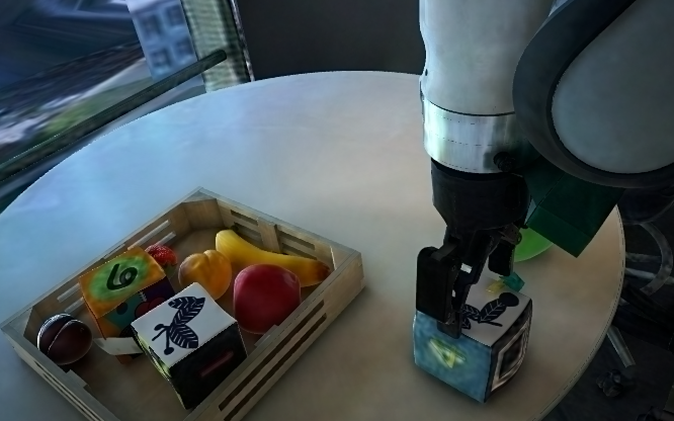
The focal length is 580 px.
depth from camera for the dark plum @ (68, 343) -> I'd estimate 24.0 inches.
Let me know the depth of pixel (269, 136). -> The camera is 39.7 inches from pixel (269, 136).
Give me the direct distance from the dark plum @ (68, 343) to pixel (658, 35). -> Close to 23.6 inches.
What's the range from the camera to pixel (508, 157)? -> Estimated at 15.0 inches.
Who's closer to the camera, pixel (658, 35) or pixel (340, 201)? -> Pixel (658, 35) is nearer.
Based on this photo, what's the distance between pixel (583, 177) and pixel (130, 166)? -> About 33.5 inches.
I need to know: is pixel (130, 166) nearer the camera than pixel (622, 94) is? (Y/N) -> N.
